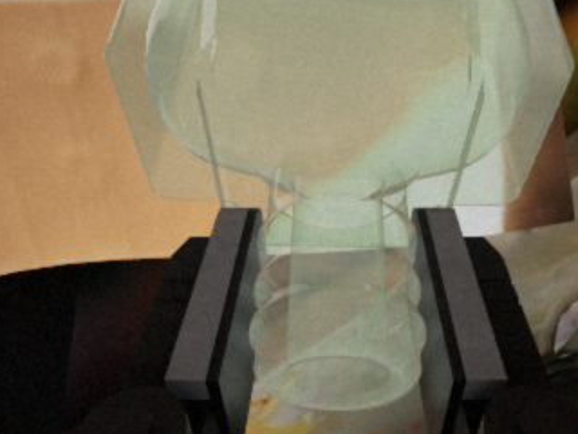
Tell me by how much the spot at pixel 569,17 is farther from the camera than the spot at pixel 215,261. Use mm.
942

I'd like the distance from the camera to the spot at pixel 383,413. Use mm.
564

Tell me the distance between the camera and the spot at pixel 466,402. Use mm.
64

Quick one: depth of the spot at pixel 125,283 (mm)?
1109

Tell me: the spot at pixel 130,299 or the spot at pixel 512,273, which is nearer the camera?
spot at pixel 512,273

